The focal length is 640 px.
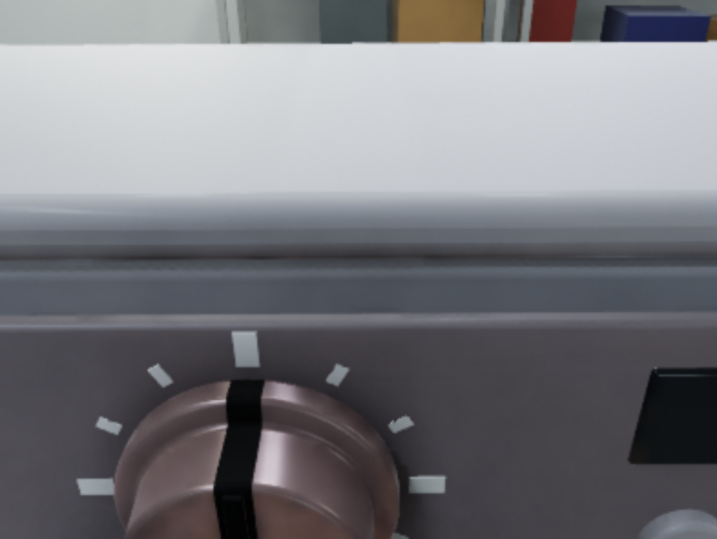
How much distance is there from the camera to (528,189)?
9.4cm

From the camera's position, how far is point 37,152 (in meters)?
0.112

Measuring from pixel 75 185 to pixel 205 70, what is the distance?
0.088 meters

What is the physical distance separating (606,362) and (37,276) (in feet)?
0.296

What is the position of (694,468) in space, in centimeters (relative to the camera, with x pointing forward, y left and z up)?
(11.3, -6.0, -3.6)

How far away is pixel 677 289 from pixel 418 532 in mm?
64

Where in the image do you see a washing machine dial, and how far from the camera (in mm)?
(254, 461), 93 mm

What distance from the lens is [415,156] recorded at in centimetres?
10.8

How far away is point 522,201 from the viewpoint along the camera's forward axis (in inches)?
3.61

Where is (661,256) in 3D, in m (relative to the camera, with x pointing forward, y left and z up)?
(0.096, -0.046, 0.002)

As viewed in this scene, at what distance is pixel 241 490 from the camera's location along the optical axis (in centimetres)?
9.0

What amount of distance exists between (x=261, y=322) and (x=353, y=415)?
0.022m

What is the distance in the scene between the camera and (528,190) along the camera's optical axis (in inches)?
3.68

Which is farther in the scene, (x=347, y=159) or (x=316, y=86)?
(x=316, y=86)

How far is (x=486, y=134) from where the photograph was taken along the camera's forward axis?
0.119 meters

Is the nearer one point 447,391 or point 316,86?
point 447,391

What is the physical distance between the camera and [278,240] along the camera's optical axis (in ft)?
0.305

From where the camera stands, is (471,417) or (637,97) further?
(637,97)
